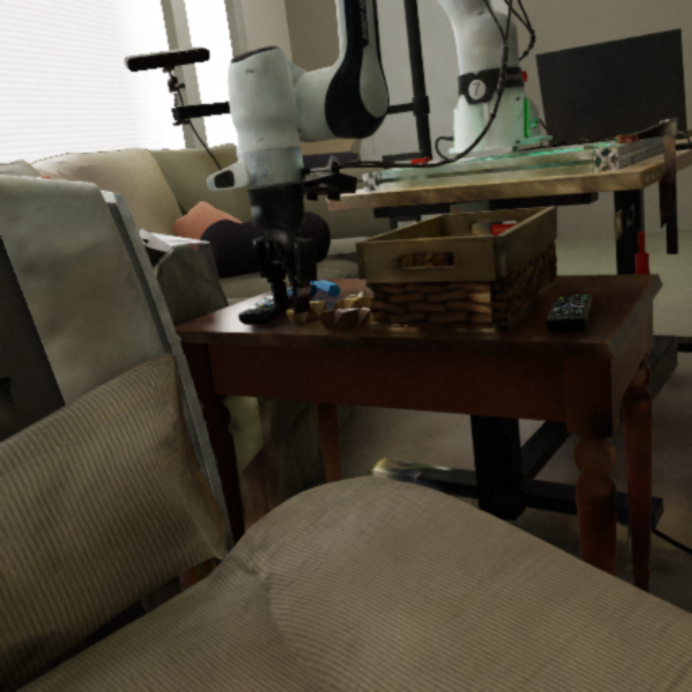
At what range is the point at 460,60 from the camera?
1.40 meters

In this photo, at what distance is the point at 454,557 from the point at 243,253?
1.81 meters

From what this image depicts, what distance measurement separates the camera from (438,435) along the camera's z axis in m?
2.12

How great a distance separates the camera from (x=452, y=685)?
1.634 feet

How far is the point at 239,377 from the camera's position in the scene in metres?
1.14

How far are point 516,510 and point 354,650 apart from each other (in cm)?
103.7

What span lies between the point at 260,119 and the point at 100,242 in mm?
355

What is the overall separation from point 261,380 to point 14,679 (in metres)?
0.60

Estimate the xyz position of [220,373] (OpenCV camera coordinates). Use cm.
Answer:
(-19.2, 4.3, 116.1)

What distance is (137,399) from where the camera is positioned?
2.200 ft

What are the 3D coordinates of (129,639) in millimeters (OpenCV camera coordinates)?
(-178, 241, 619)

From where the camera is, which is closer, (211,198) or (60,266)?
(60,266)

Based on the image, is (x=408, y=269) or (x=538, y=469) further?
(x=538, y=469)

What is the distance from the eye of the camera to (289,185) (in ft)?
3.33

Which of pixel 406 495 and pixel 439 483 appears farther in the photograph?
pixel 439 483

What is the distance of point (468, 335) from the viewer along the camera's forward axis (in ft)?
3.08

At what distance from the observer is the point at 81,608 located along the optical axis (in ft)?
1.99
